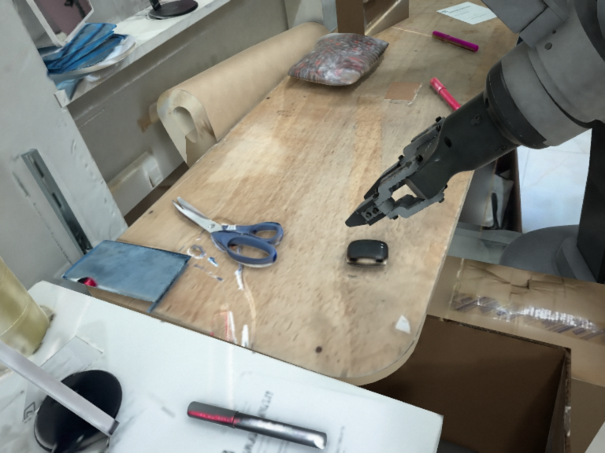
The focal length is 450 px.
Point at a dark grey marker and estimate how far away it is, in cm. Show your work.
Location: (259, 425)
Edges: (234, 419), (326, 441)
Size in the image = sqrt((326 - 234)**2 + (441 - 419)**2) = 95 px
True size ~ 8.7 cm
Distance from the camera = focal length * true size / size in the image = 450 * 8.7 / 95 = 41.2 cm
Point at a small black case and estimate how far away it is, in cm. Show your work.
Location: (359, 256)
Edges: (346, 253), (388, 253)
Size in the image = 388 - 346 = 42 px
True size ~ 5.2 cm
Distance from the camera = focal length * true size / size in the image = 450 * 5.2 / 42 = 55.7 cm
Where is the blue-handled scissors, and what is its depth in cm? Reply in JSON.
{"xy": [228, 239], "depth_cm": 61.7}
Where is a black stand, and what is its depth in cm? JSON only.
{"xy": [190, 5], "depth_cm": 80.2}
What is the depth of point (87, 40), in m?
0.630
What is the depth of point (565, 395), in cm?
63.9
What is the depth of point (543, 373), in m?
0.740
